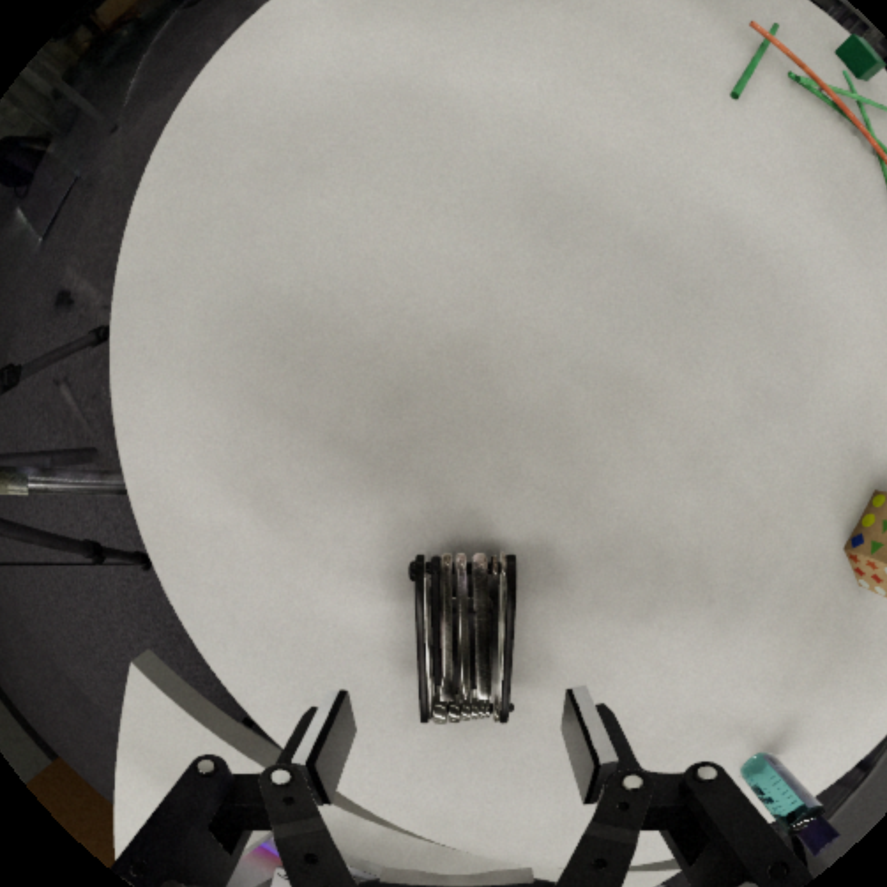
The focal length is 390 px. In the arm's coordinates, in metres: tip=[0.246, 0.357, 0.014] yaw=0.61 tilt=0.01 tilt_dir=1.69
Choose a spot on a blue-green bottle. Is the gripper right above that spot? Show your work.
Blue-green bottle: pixel (762, 760)
Where the gripper would land: (462, 668)
Error right in the picture: about 0.236 m
Error up in the picture: about -0.167 m
Picture right, in the arm's axes = (cos(yaw), sin(yaw)) = (cos(0.61), sin(0.61)) = (0.820, 0.573)
Picture up, in the arm's axes = (-sin(yaw), cos(yaw)) = (-0.573, 0.820)
Move = error right * picture right + error up * picture up = 0.236 * (0.820, 0.573) + (-0.167) * (-0.573, 0.820) = (0.289, -0.002) m
Target = tip + move = (0.246, 0.357) + (0.289, -0.002) = (0.535, 0.355) m
Distance to move = sqrt(0.289^2 + (-0.002)^2) = 0.289 m
Lined up (within 0.02 m)? 0.289 >= 0.02, so no
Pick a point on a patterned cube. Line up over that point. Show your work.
Patterned cube: pixel (873, 548)
Where the gripper would land: (462, 668)
Error right in the picture: about 0.267 m
Error up in the picture: about 0.017 m
Picture right, in the arm's axes = (cos(yaw), sin(yaw)) = (cos(0.61), sin(0.61)) = (0.820, 0.573)
Picture up, in the arm's axes = (-sin(yaw), cos(yaw)) = (-0.573, 0.820)
Move = error right * picture right + error up * picture up = 0.267 * (0.820, 0.573) + 0.017 * (-0.573, 0.820) = (0.209, 0.167) m
Target = tip + move = (0.246, 0.357) + (0.209, 0.167) = (0.455, 0.524) m
Distance to move = sqrt(0.209^2 + 0.167^2) = 0.268 m
Lined up to begin with (within 0.02 m)? 0.268 >= 0.02, so no
